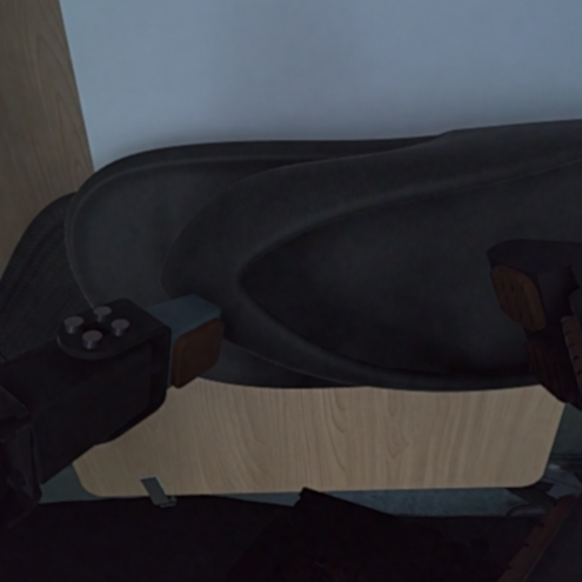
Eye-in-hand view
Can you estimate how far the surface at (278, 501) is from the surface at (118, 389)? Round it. 152 cm
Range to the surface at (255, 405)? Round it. 43 cm
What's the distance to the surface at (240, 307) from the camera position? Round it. 11 cm
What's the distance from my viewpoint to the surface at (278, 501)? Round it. 140 cm
